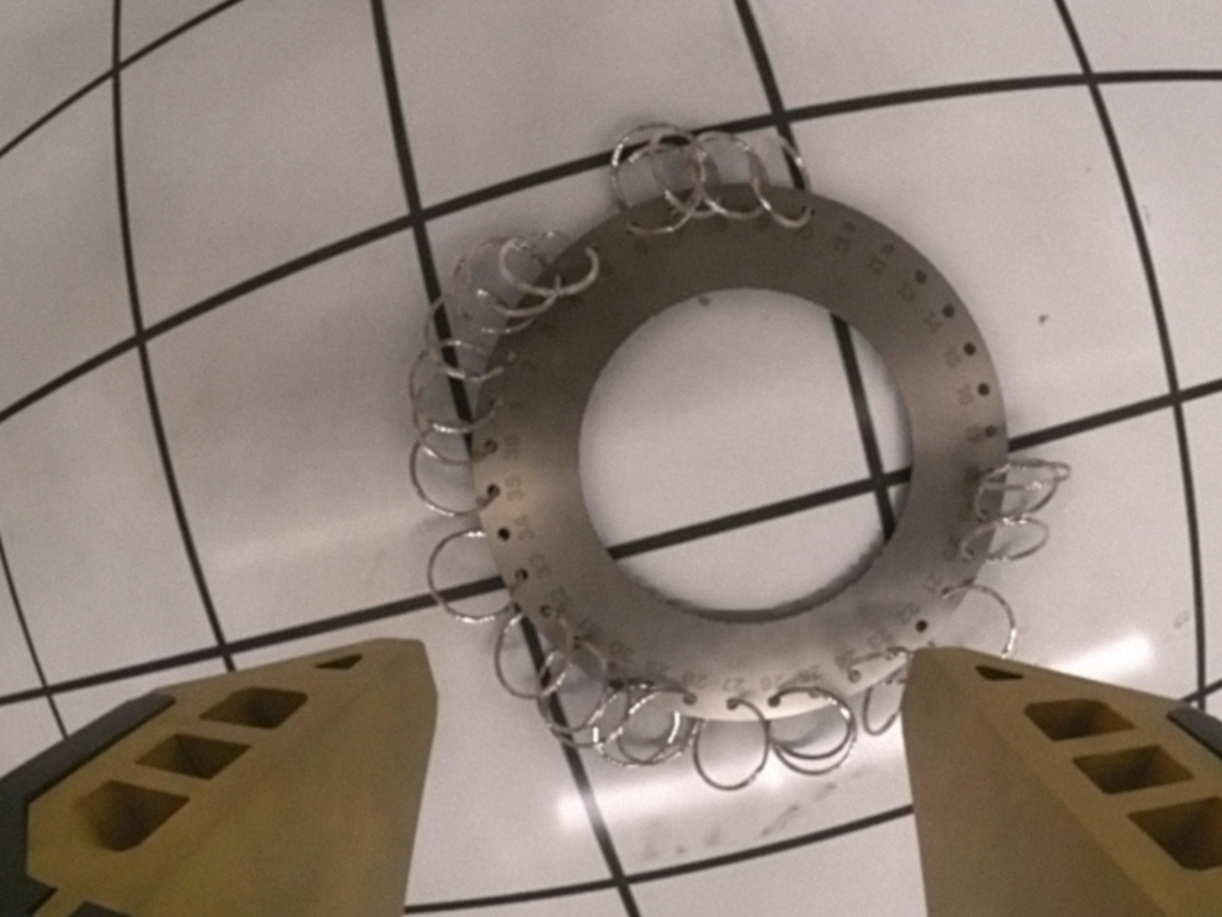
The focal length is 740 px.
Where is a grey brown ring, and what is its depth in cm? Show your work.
Pixel: (927, 526)
Edges: (510, 618), (956, 292)
Size in the image = √((956 - 510)² + (618 - 292)²) = 552 px
True size ≈ 14.4 cm
Depth = focal length · true size / size in the image = 740 · 14.4 / 552 = 19.3 cm
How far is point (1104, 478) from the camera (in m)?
0.190
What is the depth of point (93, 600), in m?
0.189
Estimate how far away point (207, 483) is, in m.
0.186
